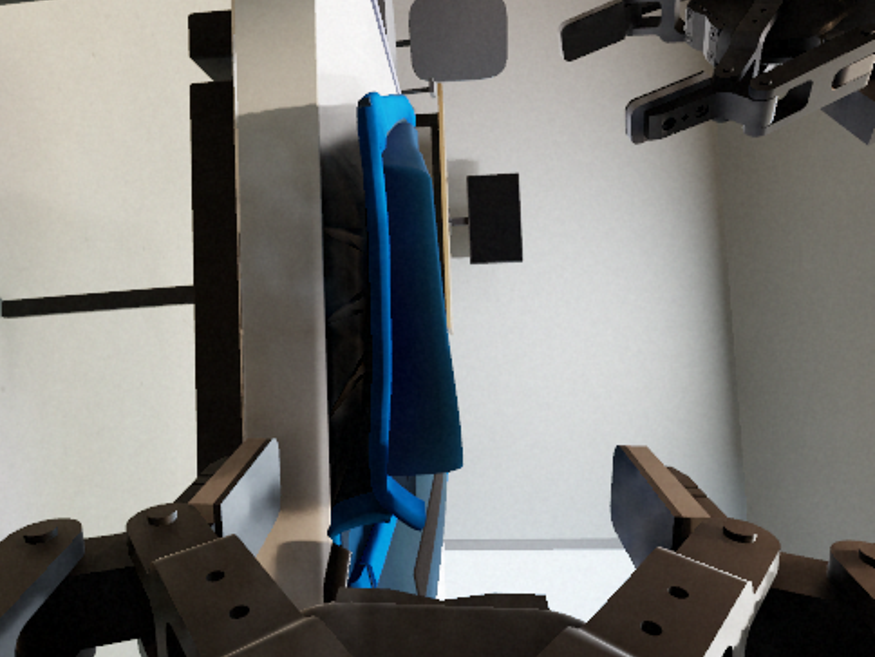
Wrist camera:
TCP correction for pixel column 836, row 104	Right by 227 mm and up by 132 mm
pixel column 827, row 93 above/below tool axis (wrist cam)	Up by 121 mm
pixel column 827, row 93 side relative to gripper (left/right)	Right
